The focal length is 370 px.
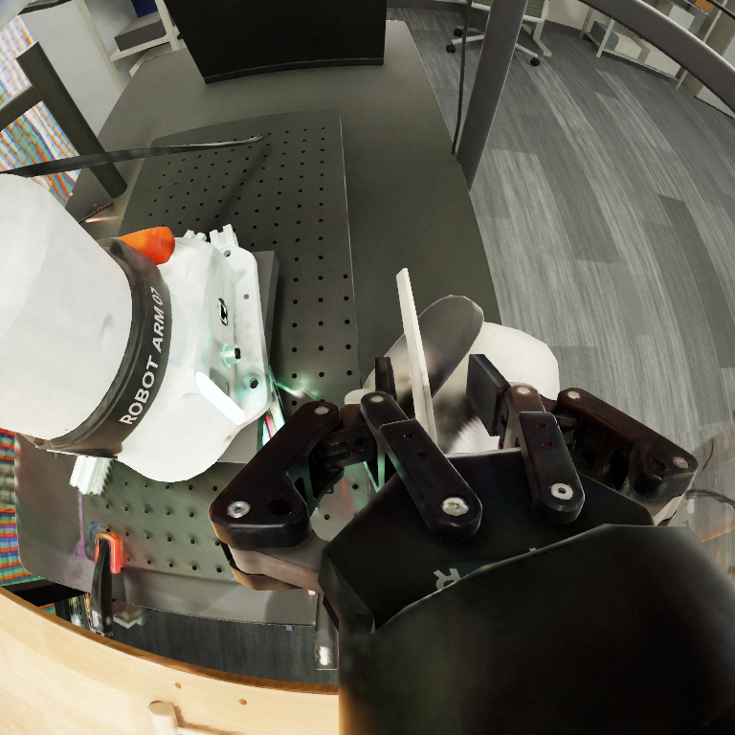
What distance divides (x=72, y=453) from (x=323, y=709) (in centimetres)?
35.9

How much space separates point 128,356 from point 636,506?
20.4 centimetres

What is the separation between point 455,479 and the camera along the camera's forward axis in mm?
79

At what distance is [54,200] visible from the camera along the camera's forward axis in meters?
0.107

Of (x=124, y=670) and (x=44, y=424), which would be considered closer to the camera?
(x=44, y=424)

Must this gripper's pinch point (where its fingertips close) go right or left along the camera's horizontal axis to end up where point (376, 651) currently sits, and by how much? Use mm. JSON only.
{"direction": "left", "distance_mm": 27}

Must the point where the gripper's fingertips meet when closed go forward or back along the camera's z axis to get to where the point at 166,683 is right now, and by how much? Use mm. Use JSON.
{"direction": "forward", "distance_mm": 106}

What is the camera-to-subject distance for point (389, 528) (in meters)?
0.075

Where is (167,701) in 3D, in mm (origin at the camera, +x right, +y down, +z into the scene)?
(-236, 394, 270)

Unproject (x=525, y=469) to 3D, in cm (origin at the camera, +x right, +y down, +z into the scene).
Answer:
(4.1, 2.6, 8.8)

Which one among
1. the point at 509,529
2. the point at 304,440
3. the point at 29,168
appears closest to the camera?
the point at 509,529

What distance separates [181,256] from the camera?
239mm

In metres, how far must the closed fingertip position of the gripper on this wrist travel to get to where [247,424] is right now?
0.171

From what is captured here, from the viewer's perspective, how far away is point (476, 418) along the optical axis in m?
0.189

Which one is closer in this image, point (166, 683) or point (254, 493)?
point (254, 493)

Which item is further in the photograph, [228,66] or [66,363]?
[228,66]

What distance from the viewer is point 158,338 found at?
17.9 cm

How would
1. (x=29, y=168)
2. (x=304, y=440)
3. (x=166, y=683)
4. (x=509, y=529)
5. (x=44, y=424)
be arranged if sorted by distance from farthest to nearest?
1. (x=166, y=683)
2. (x=29, y=168)
3. (x=44, y=424)
4. (x=304, y=440)
5. (x=509, y=529)

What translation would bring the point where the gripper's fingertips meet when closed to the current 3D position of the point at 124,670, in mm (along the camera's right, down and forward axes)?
(-324, 365, 106)

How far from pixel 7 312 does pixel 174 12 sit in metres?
0.618

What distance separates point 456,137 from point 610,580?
0.512 m

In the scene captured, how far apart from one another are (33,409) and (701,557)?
20.3 cm

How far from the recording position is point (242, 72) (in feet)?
1.681

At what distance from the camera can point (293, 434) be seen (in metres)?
0.106

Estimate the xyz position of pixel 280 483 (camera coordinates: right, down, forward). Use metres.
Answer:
(-0.021, 0.028, 0.086)

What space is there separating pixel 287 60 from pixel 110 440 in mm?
678

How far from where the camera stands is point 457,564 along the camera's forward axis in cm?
6.5
